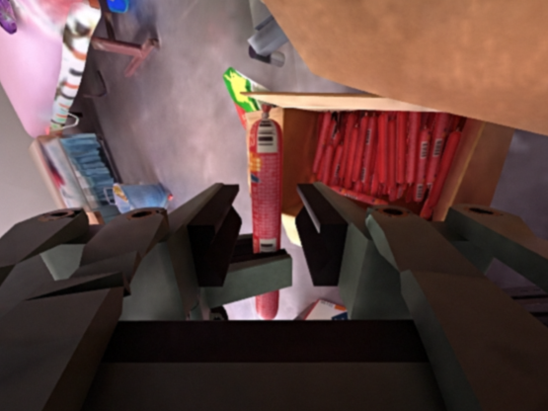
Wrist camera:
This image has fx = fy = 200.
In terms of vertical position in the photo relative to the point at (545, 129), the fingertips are further down.
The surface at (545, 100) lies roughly 130 mm from the fingertips.
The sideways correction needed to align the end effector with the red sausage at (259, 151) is 5 mm to the left.
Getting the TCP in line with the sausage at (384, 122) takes 234 mm to the right and 56 mm up.
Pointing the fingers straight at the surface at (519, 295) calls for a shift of 348 mm to the right and 169 mm down.
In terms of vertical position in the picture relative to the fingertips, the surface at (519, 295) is further down.
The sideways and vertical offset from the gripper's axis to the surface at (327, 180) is 149 mm to the right and 72 mm down.
